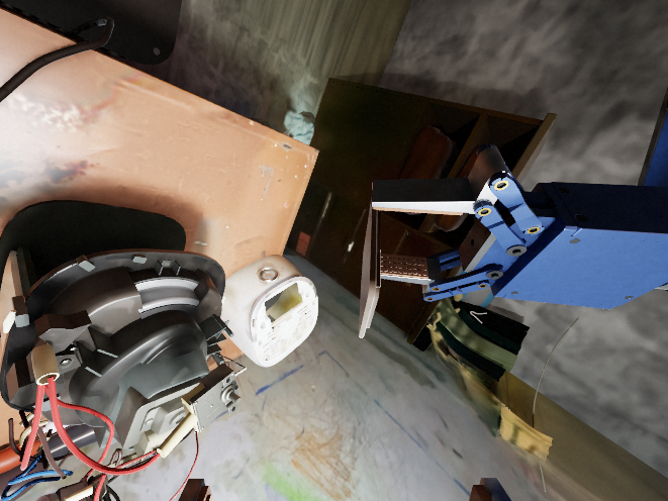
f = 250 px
the black power cord at (38,62) vertical misalignment, end effector frame = up by 0.196m
the black power cord at (38,62) side relative to gripper (left/right) = left
forward gap from the fingertips along the gripper's pointing direction to the point at (445,202) = 0.083m
side shift to align with the point at (445,202) = right by 0.066m
jaw tip to the point at (122,418) distance = 0.230m
the black power cord at (38,62) forward distance from tips along the gripper's pointing direction = 0.211m
